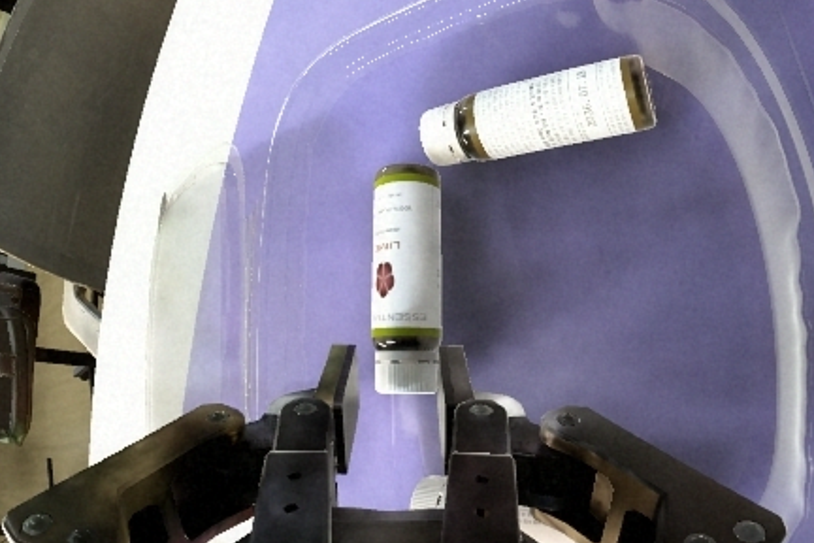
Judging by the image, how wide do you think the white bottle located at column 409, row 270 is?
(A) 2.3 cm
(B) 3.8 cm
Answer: A
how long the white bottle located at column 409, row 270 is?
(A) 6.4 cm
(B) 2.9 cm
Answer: A
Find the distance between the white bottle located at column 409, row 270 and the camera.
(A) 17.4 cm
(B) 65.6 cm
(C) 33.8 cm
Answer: A
